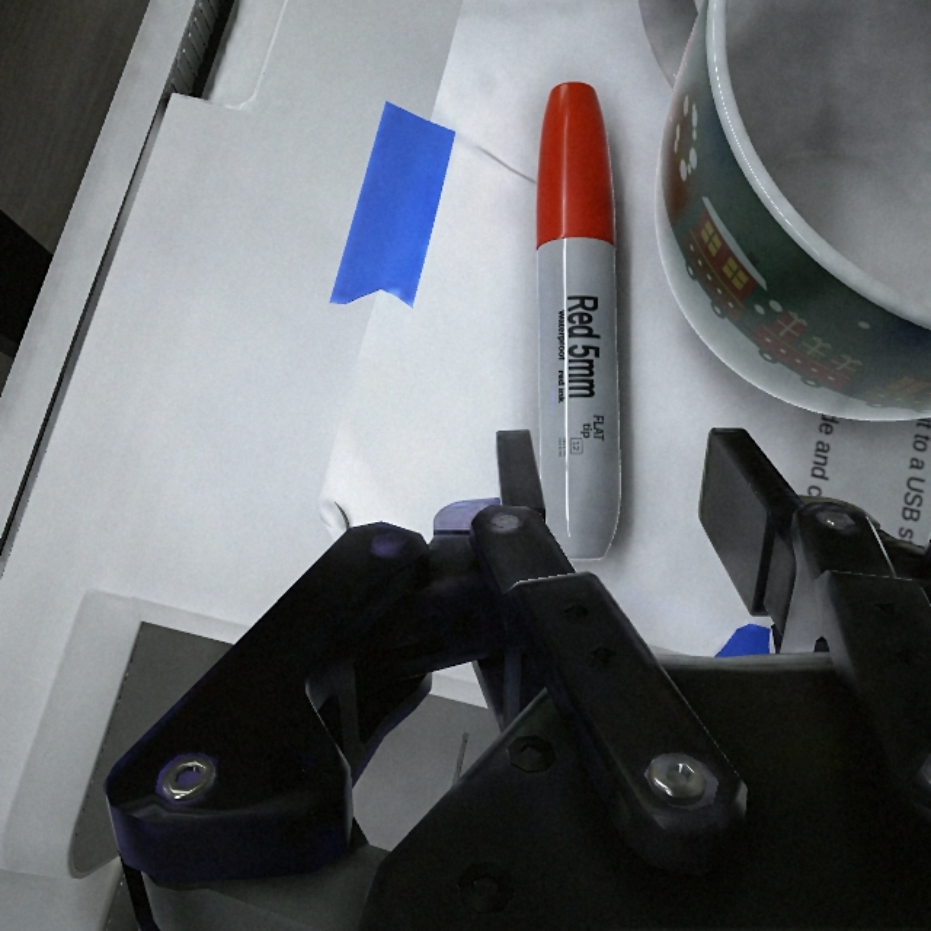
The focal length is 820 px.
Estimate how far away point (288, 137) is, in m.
0.250
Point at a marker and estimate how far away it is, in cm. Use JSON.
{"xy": [568, 345], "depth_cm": 21.9}
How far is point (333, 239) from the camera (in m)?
0.244
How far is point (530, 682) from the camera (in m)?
0.106
